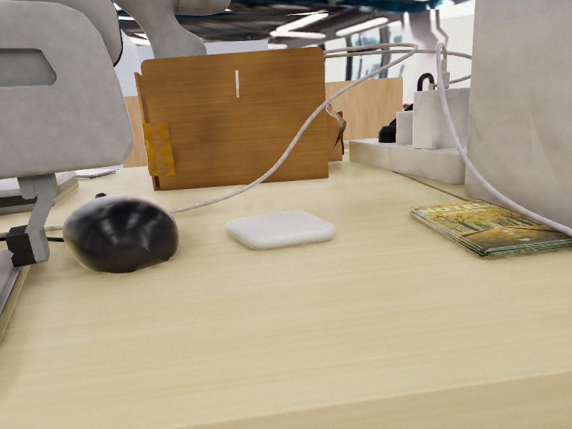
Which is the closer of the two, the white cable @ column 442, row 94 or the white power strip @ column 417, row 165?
the white cable
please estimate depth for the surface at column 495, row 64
about 26.1 centimetres
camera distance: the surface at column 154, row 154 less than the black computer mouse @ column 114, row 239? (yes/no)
no
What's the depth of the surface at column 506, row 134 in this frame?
about 25.9 centimetres
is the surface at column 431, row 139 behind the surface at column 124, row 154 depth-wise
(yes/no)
yes
